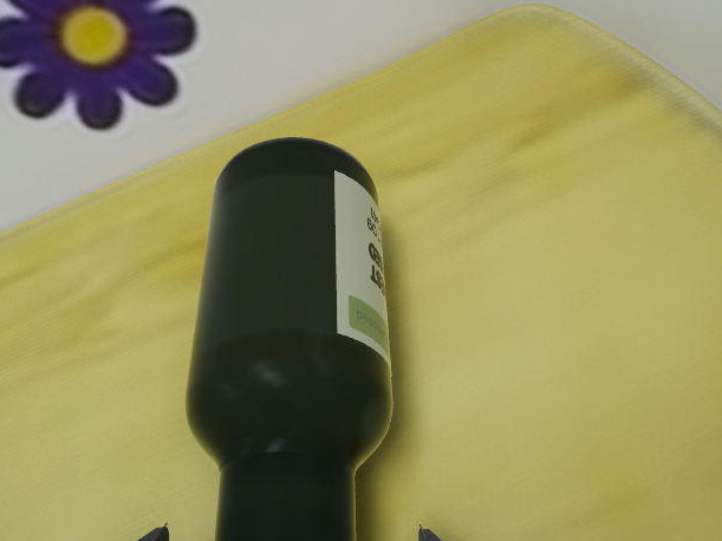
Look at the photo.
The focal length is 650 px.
**Question:** How far does the spot at (247, 504) lie from the point of view of this shot? A rough figure will do.
**Answer:** roughly 0.12 meters

**Question:** What's the depth of the dark green oil bottle near (281, 417) in this frame? A rough figure will do.
**Answer:** roughly 0.12 meters

**Question:** What is the distance between the camera and the spot at (288, 540)? A rough figure will do.
**Answer:** roughly 0.11 meters

**Question:** Guess how far the spot at (232, 201) is from the lens. A rough figure will do.
**Answer:** roughly 0.16 meters

**Question:** camera to the spot at (246, 379) distance pls
A rough figure will do.
**Answer:** roughly 0.13 meters

**Question:** How far is the spot at (375, 367) located from the spot at (246, 379)? A rough figure will do.
**Answer:** roughly 0.03 meters

**Question:** what is distance of the spot at (241, 395) to the camera
A rough figure will do.
**Answer:** roughly 0.13 meters

**Question:** what's the real distance the dark green oil bottle near (281, 417) to the spot at (241, 395)
A rough figure will do.
**Answer:** roughly 0.01 meters

